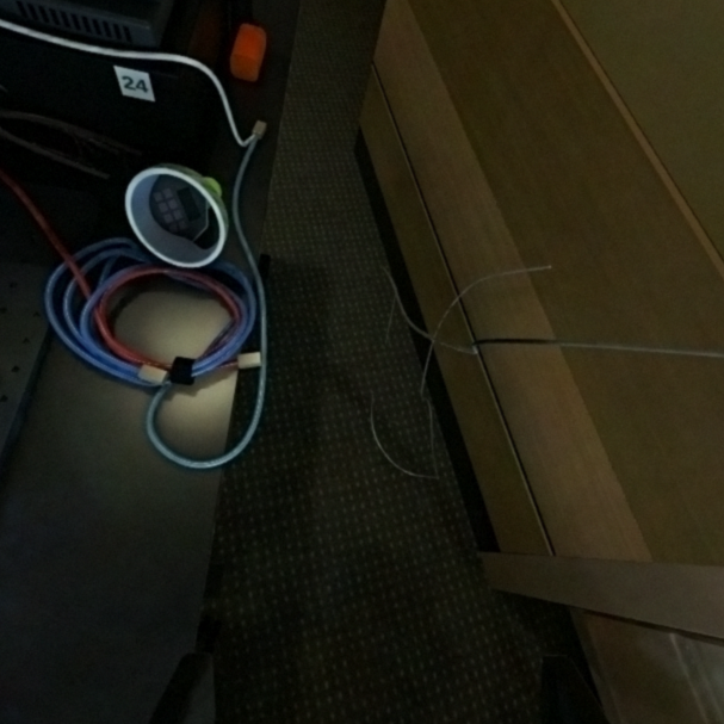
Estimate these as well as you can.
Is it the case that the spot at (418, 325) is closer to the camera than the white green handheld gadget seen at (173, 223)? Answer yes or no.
No.
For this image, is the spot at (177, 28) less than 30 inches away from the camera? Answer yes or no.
Yes.
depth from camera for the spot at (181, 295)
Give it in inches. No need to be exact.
Depth: 16 inches.
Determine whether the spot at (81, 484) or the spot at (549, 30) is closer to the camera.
The spot at (81, 484) is closest.
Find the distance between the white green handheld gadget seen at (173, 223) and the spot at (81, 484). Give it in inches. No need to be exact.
Just about 10 inches.
